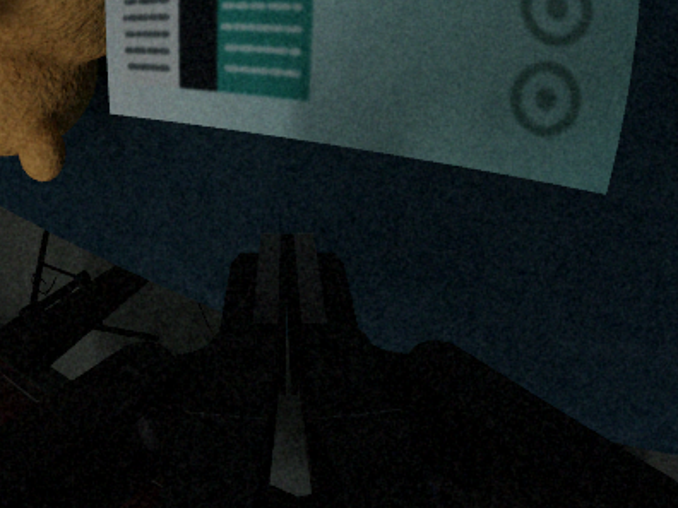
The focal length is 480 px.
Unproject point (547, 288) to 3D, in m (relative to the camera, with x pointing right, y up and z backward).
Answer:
(0.106, -0.019, -0.231)

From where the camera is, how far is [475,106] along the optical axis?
0.378 feet

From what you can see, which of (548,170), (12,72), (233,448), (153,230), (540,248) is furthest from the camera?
(153,230)

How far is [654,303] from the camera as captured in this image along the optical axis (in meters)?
0.215

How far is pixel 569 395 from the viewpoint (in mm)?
255

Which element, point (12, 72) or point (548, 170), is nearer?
point (548, 170)

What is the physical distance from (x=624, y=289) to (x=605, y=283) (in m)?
0.012

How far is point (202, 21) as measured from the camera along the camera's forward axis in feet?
0.413

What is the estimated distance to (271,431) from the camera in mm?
92

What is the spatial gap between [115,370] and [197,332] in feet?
4.572

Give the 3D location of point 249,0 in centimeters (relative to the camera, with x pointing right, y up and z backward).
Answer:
(-2.4, 7.0, -11.9)

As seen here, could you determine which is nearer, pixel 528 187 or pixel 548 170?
pixel 548 170

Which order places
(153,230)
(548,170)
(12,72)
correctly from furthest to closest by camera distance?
(153,230)
(12,72)
(548,170)

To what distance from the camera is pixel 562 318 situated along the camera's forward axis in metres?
0.236

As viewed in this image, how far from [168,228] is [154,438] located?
0.229 meters

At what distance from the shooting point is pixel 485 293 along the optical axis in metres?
0.243

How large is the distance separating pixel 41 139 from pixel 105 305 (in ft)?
2.965

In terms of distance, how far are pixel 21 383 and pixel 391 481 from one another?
815mm

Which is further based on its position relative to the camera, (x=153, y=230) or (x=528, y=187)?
(x=153, y=230)

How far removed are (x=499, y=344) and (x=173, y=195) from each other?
8.22 inches

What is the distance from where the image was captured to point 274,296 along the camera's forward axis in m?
0.100

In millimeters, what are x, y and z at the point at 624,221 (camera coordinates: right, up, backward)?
(137, 11, -203)

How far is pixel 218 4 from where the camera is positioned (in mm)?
122
